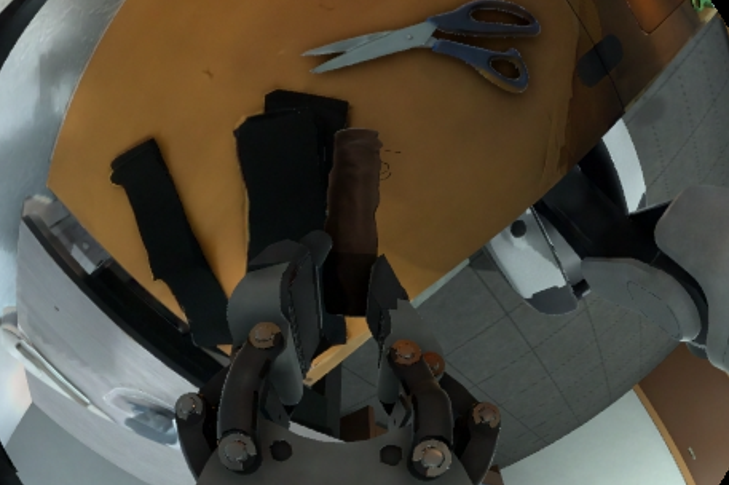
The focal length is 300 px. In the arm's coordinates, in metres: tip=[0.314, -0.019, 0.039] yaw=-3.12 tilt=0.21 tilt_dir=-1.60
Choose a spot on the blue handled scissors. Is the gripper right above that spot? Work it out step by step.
Blue handled scissors: pixel (463, 24)
Spot straight below the gripper: (351, 187)
Offset right in the picture ≈ 0.082 m
Offset up in the picture ≈ 0.141 m
Picture right, in the arm's axes = (cos(yaw), sin(yaw)) = (cos(-3.12), sin(-3.12)) = (-1.000, -0.022)
Picture up, in the arm's axes = (-sin(yaw), cos(yaw)) = (0.022, -1.000)
Move = offset right × picture right + offset up × picture up = 0.082 × (-1.000, -0.022) + 0.141 × (0.022, -1.000) = (-0.079, -0.143) m
Goal = tip + move = (0.314, -0.019) + (-0.079, -0.143) = (0.235, -0.162) m
Distance to move = √((-0.079)² + (-0.143)²) = 0.163 m
Lined up (within 0.02 m)? 0.163 ≥ 0.02, so no
